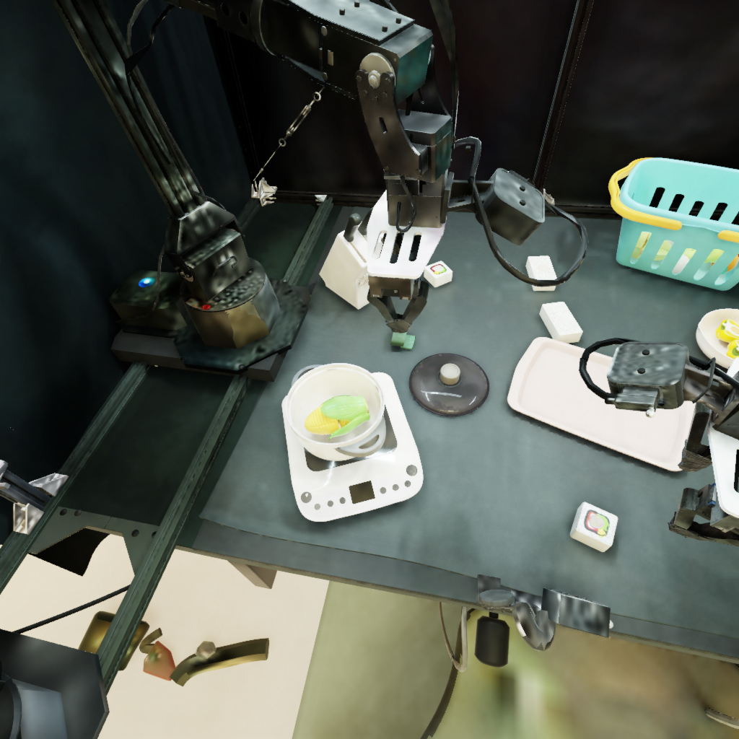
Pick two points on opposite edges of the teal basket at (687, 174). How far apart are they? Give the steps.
True span ≈ 20.7 cm
Opposite edges: (673, 159), (673, 278)
Span in pixels = 278 - 159 = 119 px
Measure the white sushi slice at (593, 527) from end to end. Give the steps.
True span ≈ 4.2 cm
Opposite edges: (586, 544), (602, 509)
Span in pixels = √((602 - 586)² + (544 - 509)²) = 38 px
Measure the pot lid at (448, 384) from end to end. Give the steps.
True span ≈ 11.4 cm
Opposite edges: (409, 384), (489, 384)
Span in pixels = 489 - 409 = 80 px
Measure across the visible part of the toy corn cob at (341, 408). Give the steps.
True span ≈ 5.7 cm
Opposite edges: (320, 409), (366, 408)
Span in pixels = √((366 - 320)² + (409 - 408)²) = 46 px
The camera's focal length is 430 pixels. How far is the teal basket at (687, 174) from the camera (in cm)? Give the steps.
Distance = focal length × true span / span in pixels = 430 × 20.7 / 119 = 74.8 cm
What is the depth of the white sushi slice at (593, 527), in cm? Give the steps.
Distance = focal length × true span / span in pixels = 430 × 4.2 / 38 = 47.5 cm
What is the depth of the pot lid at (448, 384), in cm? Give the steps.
Distance = focal length × true span / span in pixels = 430 × 11.4 / 80 = 61.3 cm
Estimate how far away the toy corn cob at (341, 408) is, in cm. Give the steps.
Distance = focal length × true span / span in pixels = 430 × 5.7 / 46 = 53.3 cm
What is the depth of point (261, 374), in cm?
62.0
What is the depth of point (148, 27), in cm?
60.3
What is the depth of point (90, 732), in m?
0.37
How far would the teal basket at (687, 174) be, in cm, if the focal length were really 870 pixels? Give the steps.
Distance = focal length × true span / span in pixels = 870 × 20.7 / 119 = 151.3 cm
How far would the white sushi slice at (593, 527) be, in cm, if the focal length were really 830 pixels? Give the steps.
Distance = focal length × true span / span in pixels = 830 × 4.2 / 38 = 91.7 cm
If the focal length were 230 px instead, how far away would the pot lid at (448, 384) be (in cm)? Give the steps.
Distance = focal length × true span / span in pixels = 230 × 11.4 / 80 = 32.8 cm
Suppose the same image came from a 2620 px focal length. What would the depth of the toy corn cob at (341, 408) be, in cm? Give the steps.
Distance = focal length × true span / span in pixels = 2620 × 5.7 / 46 = 324.7 cm
